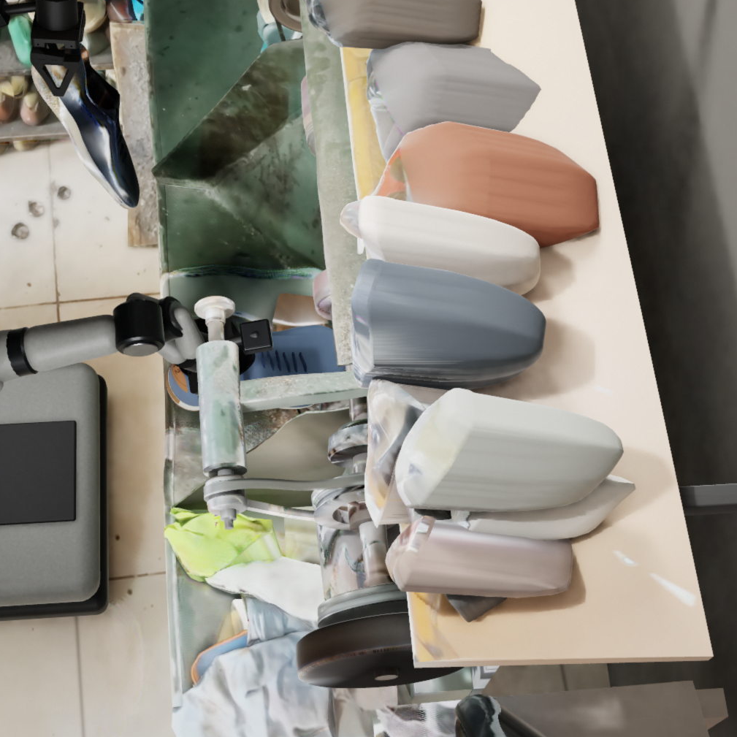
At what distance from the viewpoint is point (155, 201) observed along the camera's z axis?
9.546 feet

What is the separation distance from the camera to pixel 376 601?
1470mm

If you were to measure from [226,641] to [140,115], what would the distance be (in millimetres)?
1261

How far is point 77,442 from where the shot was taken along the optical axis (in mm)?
2608

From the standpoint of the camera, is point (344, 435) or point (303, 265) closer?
point (344, 435)

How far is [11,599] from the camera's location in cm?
249.9

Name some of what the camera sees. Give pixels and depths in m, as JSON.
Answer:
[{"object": "glossy dark shoe", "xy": [98, 106], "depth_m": 2.002}]

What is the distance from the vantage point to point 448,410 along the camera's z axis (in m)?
1.34

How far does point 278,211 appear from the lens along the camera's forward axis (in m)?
2.23

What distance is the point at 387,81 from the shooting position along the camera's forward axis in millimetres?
1614

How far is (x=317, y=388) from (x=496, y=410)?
0.28 meters

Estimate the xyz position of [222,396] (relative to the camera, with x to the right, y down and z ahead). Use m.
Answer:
(-0.165, 0.032, 1.550)

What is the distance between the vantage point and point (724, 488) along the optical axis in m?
1.52

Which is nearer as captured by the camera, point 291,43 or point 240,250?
point 291,43

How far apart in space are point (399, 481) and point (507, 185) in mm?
389

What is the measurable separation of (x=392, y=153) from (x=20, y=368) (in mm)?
591

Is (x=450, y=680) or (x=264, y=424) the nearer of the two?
(x=450, y=680)

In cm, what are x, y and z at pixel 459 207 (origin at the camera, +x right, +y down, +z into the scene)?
(10.0, -17.8, 151.4)
